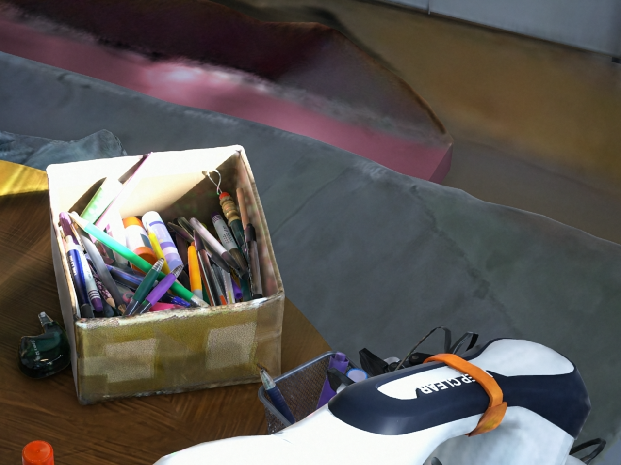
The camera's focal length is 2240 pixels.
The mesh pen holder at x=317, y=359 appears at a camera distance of 2.05 m.
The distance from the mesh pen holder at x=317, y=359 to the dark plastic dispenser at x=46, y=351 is 0.28 m.
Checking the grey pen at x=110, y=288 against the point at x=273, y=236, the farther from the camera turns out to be the point at x=273, y=236.
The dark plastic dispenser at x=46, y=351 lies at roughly 2.16 m from the camera.
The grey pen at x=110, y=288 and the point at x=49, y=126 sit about 1.07 m from each other.
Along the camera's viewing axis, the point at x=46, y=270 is 2.28 m out.
